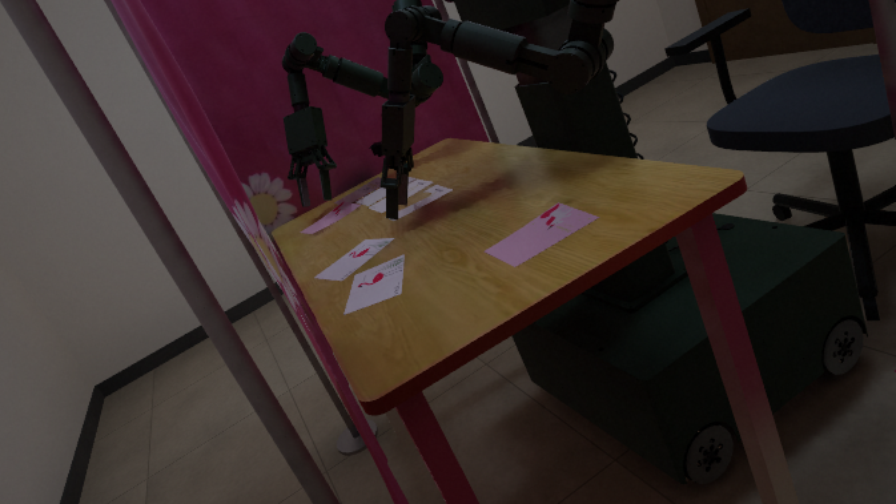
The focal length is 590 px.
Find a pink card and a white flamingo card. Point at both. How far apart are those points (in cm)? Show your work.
Pink card: at (549, 225), depth ≈ 84.9 cm
White flamingo card: at (370, 279), depth ≈ 96.3 cm
Difference across the image ≈ 27.4 cm
Depth difference = 96.3 − 84.9 = 11.4 cm
Total distance = √(difference across the image² + depth difference²) = √(27.4² + 11.4²) = 29.7 cm
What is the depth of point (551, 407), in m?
1.611
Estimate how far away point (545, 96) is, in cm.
120.8
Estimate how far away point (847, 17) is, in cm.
156.0
